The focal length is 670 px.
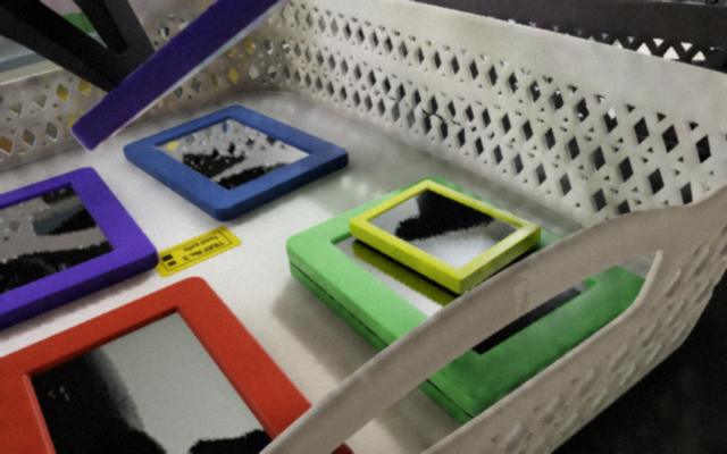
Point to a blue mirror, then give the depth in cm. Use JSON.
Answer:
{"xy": [247, 143], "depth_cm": 34.4}

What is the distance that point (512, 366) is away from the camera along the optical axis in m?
0.178

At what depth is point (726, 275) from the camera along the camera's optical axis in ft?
0.750

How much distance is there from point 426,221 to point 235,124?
0.171 metres

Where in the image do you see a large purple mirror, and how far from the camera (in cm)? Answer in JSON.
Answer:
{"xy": [227, 31], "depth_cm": 12.5}

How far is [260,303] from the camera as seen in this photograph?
0.777ft

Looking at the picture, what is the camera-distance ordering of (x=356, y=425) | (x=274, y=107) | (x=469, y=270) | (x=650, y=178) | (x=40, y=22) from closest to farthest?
(x=356, y=425) → (x=40, y=22) → (x=469, y=270) → (x=650, y=178) → (x=274, y=107)

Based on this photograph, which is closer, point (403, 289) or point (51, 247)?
point (403, 289)

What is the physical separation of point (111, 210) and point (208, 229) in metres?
0.046

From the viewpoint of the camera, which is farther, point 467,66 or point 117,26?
point 467,66

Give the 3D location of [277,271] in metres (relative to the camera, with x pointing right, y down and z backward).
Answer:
(-0.033, 0.017, -0.253)

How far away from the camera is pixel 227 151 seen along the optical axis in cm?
33.8

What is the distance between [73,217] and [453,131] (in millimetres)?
174

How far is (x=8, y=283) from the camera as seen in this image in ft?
0.834

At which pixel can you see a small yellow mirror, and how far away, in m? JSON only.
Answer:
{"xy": [457, 237], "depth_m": 0.224}

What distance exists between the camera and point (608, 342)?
14.7 cm

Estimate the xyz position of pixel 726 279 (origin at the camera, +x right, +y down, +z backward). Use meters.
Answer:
(0.123, 0.018, -0.227)

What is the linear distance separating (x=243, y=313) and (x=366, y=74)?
0.547 feet

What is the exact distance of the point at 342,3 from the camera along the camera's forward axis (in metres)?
0.351

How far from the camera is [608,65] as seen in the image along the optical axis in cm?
23.1
